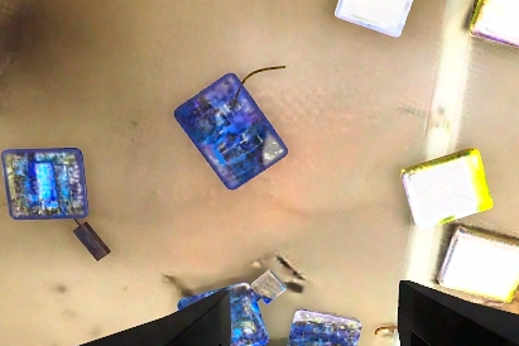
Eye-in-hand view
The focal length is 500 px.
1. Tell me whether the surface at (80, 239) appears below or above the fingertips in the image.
Above.
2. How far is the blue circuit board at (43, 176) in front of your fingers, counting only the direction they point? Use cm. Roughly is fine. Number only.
7
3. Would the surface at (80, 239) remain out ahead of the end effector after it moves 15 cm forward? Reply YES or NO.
NO.
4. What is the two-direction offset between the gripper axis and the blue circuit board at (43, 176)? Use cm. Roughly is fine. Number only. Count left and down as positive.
(11, -1)
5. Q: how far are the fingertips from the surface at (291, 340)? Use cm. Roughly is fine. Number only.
10
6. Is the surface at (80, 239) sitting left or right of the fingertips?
left
